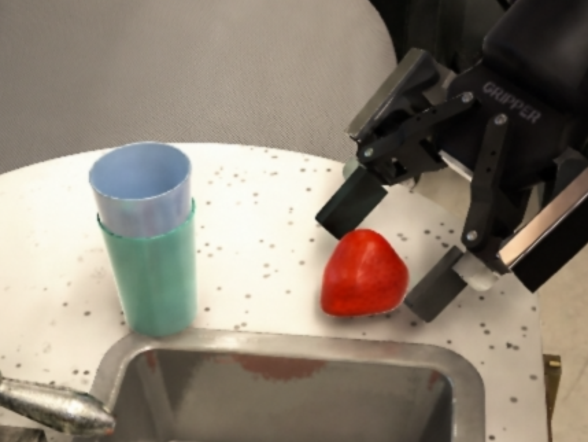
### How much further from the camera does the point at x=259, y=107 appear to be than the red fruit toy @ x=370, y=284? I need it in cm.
roughly 33.5 centimetres

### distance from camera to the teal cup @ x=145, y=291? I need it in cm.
roughly 48.3 centimetres

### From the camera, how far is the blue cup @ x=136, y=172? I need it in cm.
roughly 49.2 centimetres

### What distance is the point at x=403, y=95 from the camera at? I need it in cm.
roughly 52.6 centimetres

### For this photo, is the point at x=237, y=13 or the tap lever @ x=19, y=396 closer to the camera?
the tap lever @ x=19, y=396

